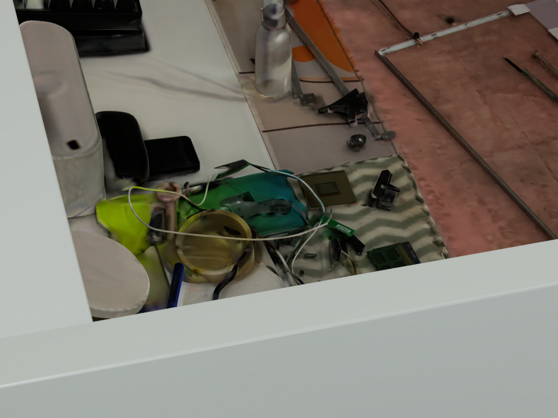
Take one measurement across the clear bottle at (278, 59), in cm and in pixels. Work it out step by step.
Real size ≈ 3.1 cm
Edges: (255, 59), (291, 59)
Size in pixels = 291 - 255 = 36 px
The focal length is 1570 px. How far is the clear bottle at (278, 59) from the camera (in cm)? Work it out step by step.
Depth = focal length · real size / size in pixels = 1570 · 3.1 / 36 = 135.2 cm
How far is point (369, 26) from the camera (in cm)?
141.1
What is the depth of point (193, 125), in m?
1.313
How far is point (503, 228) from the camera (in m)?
1.222
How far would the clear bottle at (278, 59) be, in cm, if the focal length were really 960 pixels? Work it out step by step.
Depth = focal length · real size / size in pixels = 960 · 3.1 / 36 = 82.7 cm
